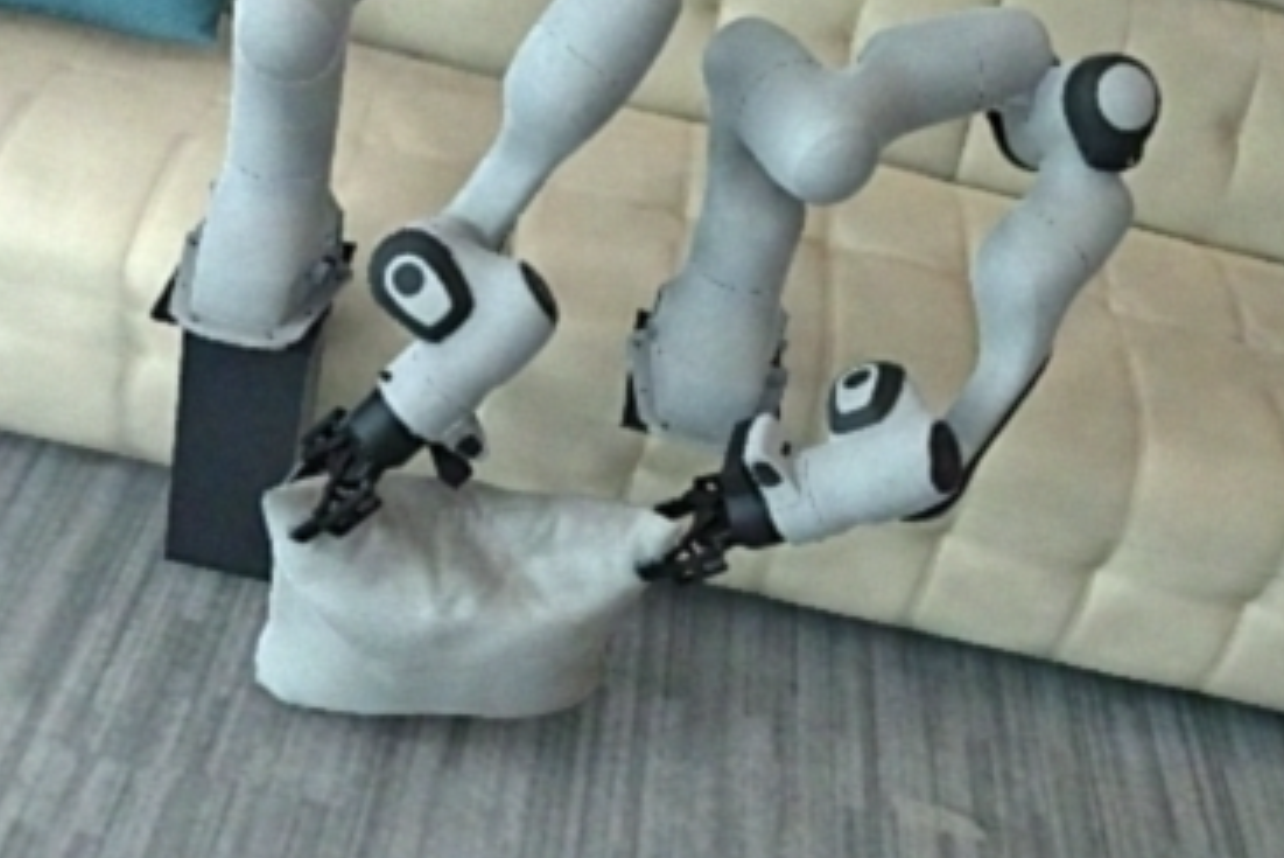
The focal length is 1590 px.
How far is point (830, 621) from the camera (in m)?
2.10
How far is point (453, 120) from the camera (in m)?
2.17
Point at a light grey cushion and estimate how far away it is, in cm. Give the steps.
Position in the image: (446, 572)
Endpoints: (273, 588), (635, 604)
Size in pixels = √((635 - 273)² + (604 - 588)²) = 362 px
Actual size ≈ 37.7 cm
Distance from the camera = focal length × actual size / size in pixels = 1590 × 37.7 / 362 = 165.6 cm
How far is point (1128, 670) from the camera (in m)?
2.04
